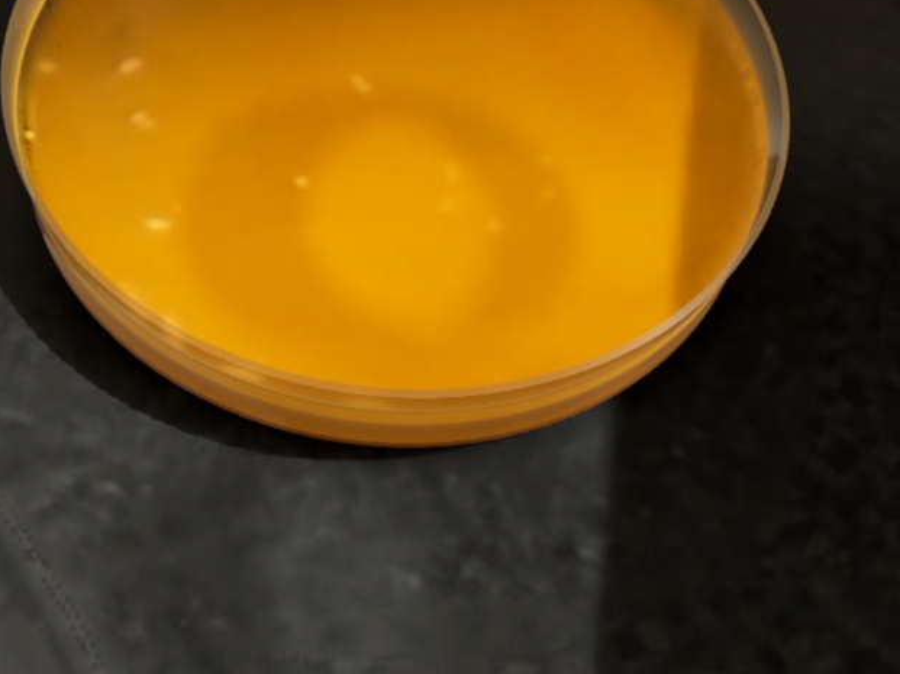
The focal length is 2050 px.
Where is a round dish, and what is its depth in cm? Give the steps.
Location: (547, 44)
Endpoints: (10, 143), (788, 143)
Span in the image = 788 - 10 = 778 px
True span ≈ 11.2 cm
Distance from the camera = focal length × true span / span in the image = 2050 × 11.2 / 778 = 29.5 cm
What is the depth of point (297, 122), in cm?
29.7
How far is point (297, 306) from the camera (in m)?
0.277
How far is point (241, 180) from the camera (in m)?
0.289
